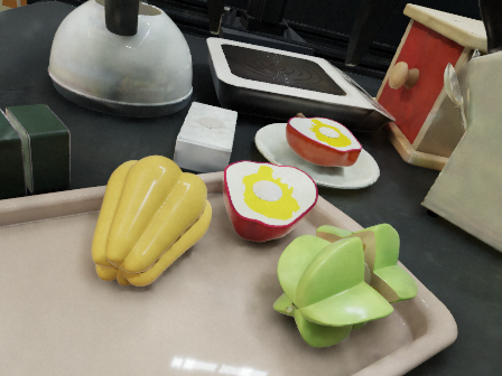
Prompt: I'm about to grab the halved toy apple at (x=262, y=214). How wide is it?
Response: About 51mm, judging by the image.

Prompt: I'm about to grab the yellow toy bell pepper at (x=146, y=221). How wide is it?
Response: About 40mm, judging by the image.

Prompt: Tell me the distance from the viewpoint to the toy cooker at (x=305, y=76).
Response: 400mm.

Prompt: The yellow toy bell pepper at (x=146, y=221) and the halved toy apple at (x=262, y=214): which of them is farther from the lens?
Response: The halved toy apple sits farther back.

